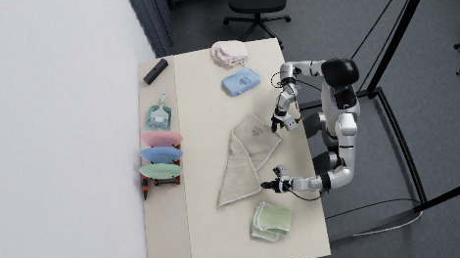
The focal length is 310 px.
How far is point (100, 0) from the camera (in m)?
1.239
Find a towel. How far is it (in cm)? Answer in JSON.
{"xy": [238, 49], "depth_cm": 158.1}
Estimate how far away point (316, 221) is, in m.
1.262
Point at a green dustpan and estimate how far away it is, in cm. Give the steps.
Location: (160, 112)
Opposite edges: (147, 111), (172, 111)
Size in pixels = 172 − 147 = 25 px
Physical size ≈ 13.2 cm
Depth = focal length × physical size ÷ size in pixels = 310 × 13.2 ÷ 25 = 163.7 cm
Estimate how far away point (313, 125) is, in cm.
154.2
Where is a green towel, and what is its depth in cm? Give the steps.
Location: (268, 217)
Opposite edges: (252, 218), (290, 226)
Size in pixels = √((290 − 252)² + (226 − 218)²) = 39 px
Physical size ≈ 16.9 cm
Depth = focal length × physical size ÷ size in pixels = 310 × 16.9 ÷ 39 = 134.3 cm
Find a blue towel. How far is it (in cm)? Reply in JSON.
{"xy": [244, 79], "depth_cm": 152.5}
